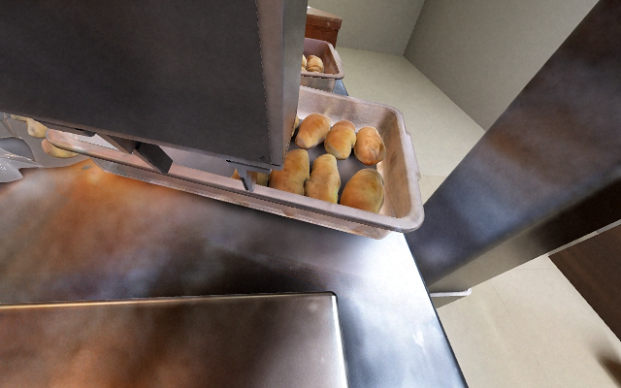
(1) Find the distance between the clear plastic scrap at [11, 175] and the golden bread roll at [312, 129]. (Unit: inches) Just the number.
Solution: 18.4
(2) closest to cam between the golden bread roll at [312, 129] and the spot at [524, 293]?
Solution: golden bread roll at [312, 129]
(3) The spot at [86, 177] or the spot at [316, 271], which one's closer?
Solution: spot at [316, 271]
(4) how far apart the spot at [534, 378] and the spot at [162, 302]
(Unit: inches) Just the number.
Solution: 65.6
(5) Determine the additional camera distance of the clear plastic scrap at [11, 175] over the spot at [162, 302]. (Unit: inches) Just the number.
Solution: 4.0
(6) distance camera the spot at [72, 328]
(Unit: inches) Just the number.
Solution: 7.1
